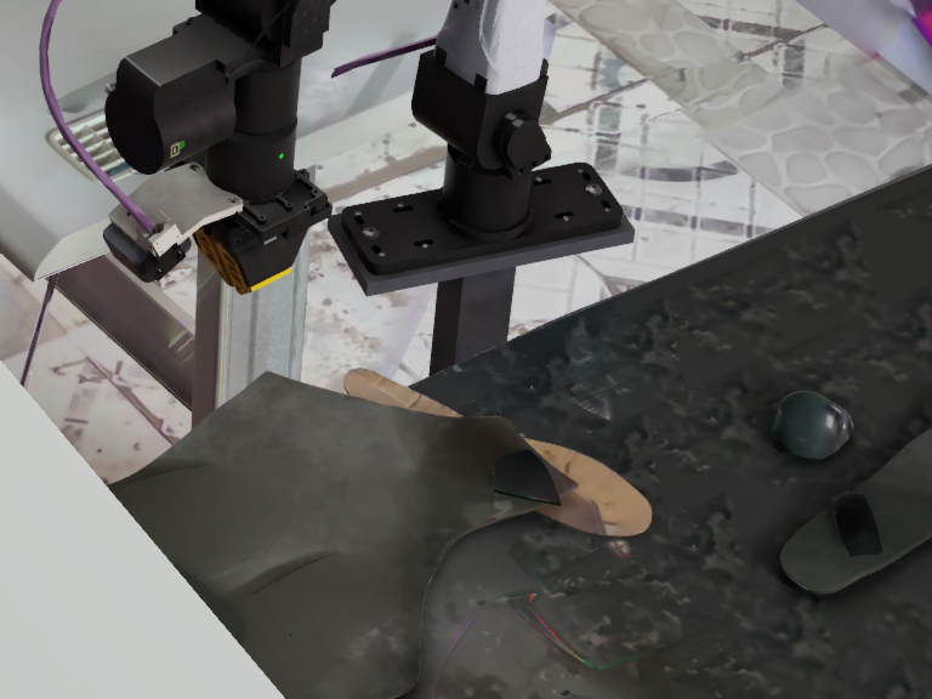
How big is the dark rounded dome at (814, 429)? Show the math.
Actual size ~ 5.3 cm
Edge pixels: (773, 409), (843, 443)
Size in pixels = sqrt((843 - 773)**2 + (443 - 409)**2) = 78 px
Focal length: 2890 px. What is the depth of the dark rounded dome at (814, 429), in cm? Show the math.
Depth = focal length * actual size / size in pixels = 2890 * 5.3 / 78 = 196.4 cm
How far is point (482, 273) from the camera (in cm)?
210.8
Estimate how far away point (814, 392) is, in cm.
200.4
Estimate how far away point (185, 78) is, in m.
1.743
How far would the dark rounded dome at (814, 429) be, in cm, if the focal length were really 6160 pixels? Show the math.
Depth = focal length * actual size / size in pixels = 6160 * 5.3 / 78 = 418.6 cm
